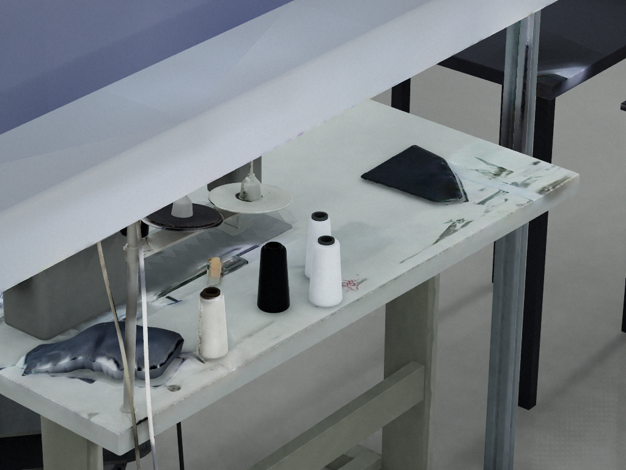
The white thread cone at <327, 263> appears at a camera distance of 3.59 m.
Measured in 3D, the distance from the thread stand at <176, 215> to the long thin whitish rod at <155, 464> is 0.39 m.
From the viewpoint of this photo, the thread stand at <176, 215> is 3.26 m away.
